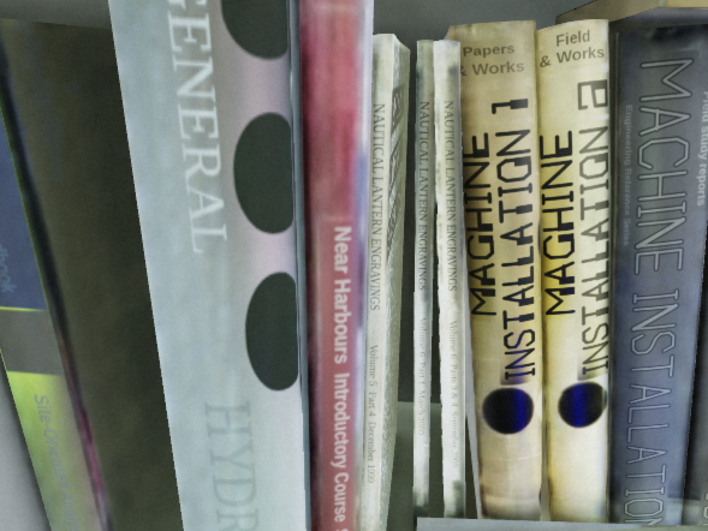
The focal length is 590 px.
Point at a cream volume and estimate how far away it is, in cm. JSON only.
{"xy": [583, 261], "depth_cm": 23.6}
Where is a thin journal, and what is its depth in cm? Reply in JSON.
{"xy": [421, 236], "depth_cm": 23.2}
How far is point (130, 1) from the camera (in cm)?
13.0
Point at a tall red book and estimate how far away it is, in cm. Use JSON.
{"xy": [334, 178], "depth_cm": 16.4}
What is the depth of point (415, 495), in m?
0.284
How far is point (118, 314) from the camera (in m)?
0.224
